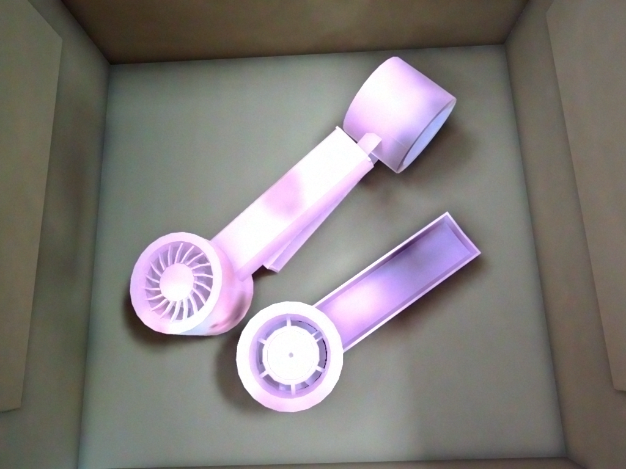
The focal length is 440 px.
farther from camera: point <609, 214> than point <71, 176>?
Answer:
no
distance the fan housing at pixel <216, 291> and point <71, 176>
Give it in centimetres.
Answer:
approximately 13.5 centimeters
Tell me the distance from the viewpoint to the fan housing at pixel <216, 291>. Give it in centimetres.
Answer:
approximately 25.1 centimeters
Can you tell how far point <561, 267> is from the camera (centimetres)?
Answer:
approximately 27.5 centimeters
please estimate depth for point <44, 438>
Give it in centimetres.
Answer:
approximately 25.5 centimeters
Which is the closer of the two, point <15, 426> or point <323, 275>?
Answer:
point <15, 426>
